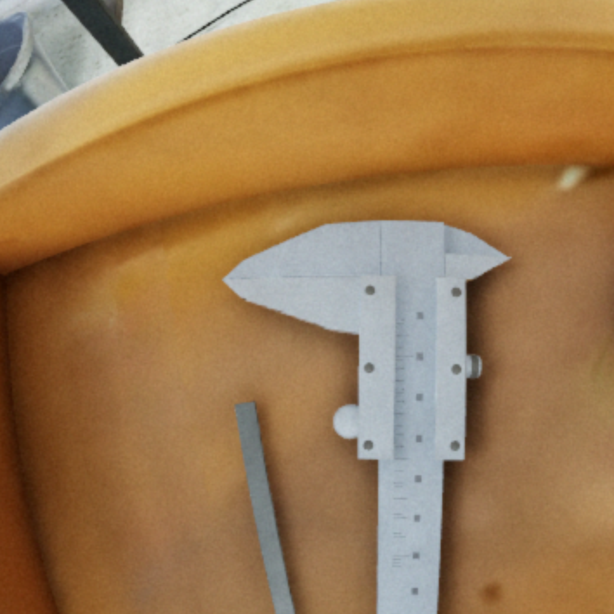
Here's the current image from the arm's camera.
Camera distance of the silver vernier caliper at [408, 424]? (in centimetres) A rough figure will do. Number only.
11
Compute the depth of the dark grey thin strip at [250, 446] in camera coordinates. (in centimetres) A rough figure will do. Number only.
12
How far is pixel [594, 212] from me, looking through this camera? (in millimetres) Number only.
119
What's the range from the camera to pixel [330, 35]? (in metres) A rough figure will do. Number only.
0.08
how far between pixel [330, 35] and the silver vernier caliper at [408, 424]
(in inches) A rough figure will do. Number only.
3
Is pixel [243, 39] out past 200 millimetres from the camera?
No.
